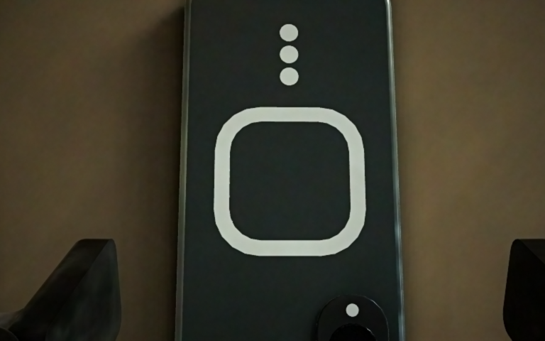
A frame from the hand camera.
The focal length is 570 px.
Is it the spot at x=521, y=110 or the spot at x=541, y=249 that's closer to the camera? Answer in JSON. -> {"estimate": "spot at x=541, y=249"}
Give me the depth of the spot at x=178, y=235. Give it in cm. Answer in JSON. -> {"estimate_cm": 18.7}
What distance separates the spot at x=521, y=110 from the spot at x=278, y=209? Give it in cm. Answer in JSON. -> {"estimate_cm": 9.7}
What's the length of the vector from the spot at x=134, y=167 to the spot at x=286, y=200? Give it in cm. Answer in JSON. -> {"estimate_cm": 5.5}
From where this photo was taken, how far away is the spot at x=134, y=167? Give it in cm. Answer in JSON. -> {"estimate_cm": 20.0}
